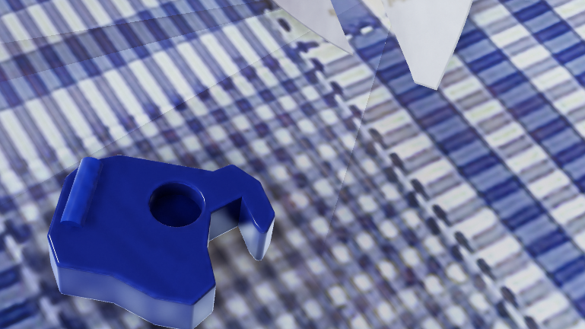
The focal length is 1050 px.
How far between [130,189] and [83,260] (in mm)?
15

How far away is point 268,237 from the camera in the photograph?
17.0 cm

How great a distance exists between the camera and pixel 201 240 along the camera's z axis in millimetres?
163

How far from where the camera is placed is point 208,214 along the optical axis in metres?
0.166

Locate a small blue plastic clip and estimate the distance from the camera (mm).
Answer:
(129, 234), 162 mm

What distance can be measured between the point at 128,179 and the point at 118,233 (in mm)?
10

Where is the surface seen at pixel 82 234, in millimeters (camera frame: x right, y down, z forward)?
(-32, 11, 162)

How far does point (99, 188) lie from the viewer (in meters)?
0.167

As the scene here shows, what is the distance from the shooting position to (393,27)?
8.23 inches

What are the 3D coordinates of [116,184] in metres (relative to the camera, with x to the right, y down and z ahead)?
(-0.028, 0.003, 0.168)

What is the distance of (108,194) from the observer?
6.55 inches

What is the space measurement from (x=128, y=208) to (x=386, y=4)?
7.6 centimetres

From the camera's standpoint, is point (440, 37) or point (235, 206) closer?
point (235, 206)

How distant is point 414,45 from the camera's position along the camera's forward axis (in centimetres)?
20.6

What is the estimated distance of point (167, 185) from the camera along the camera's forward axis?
0.170m

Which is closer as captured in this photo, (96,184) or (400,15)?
(96,184)

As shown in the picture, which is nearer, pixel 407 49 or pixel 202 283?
pixel 202 283
